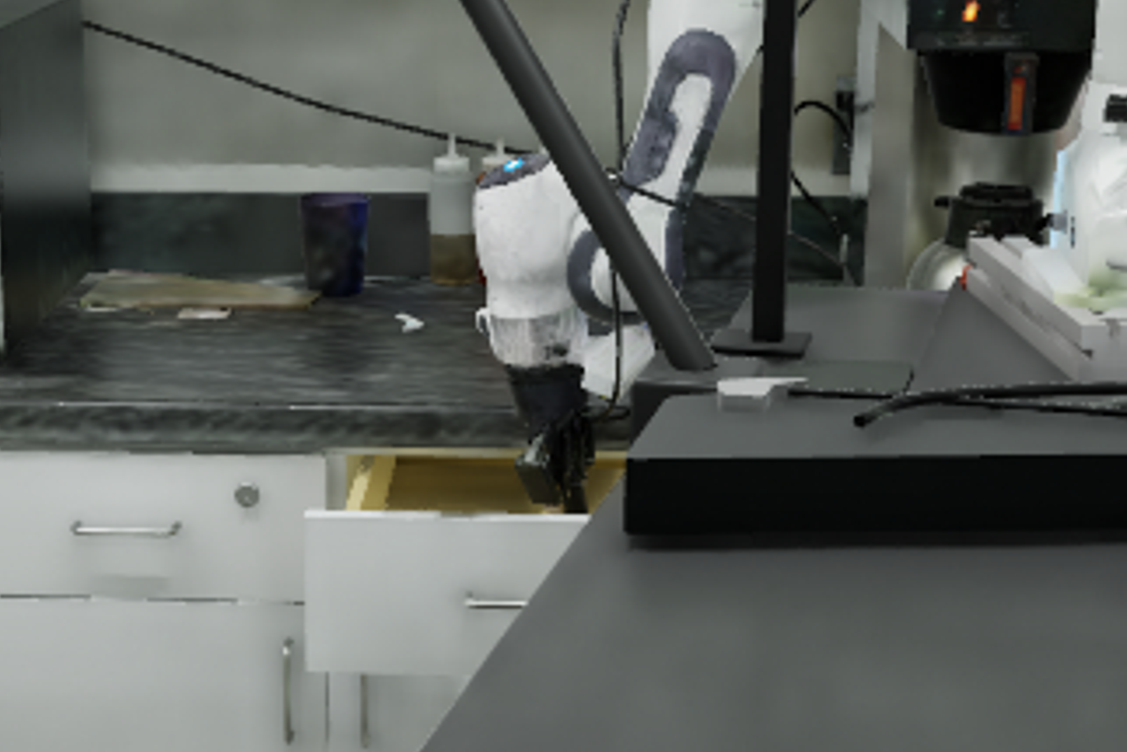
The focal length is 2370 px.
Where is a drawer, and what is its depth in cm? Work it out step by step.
Position in the image: (103, 519)
Endpoints: (126, 597), (130, 447)
Size in pixels = sqrt((130 - 126)^2 + (597 - 447)^2) = 150 px
Real size: about 15.7 cm
Distance = focal length * real size / size in pixels = 2370 * 15.7 / 150 = 248.1 cm
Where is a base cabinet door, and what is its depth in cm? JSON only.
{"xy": [117, 711], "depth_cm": 245.6}
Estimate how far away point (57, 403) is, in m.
2.354
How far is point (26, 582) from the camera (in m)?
2.424
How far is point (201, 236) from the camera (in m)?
2.898
